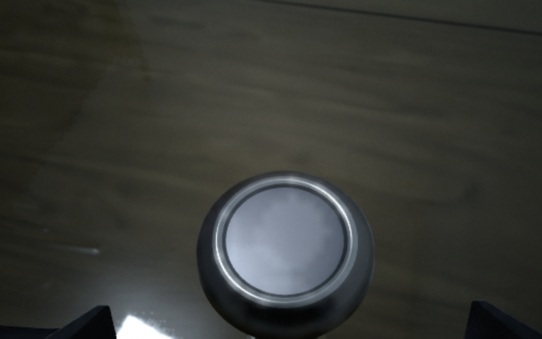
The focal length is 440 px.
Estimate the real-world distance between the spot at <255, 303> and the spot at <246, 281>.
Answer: 0.8 centimetres.
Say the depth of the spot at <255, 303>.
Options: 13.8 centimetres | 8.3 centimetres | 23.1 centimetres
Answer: 13.8 centimetres
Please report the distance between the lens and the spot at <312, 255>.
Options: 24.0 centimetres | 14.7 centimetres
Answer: 14.7 centimetres
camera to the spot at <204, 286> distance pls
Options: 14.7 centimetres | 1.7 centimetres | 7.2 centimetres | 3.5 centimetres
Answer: 14.7 centimetres
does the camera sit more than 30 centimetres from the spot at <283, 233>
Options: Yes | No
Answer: No
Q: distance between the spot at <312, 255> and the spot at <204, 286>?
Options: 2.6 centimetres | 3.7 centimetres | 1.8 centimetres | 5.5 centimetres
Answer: 3.7 centimetres
